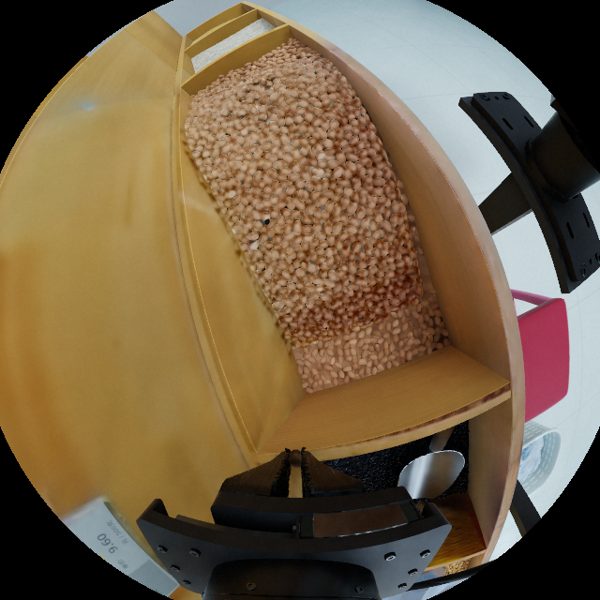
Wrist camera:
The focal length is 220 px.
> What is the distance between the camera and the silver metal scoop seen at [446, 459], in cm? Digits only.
23.2
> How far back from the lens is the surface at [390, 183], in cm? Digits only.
23.3
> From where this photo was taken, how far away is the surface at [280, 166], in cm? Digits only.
23.9
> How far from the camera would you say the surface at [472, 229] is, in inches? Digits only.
5.0
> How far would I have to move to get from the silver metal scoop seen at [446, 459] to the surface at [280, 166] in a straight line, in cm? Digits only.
48.1
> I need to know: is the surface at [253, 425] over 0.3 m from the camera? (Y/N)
N
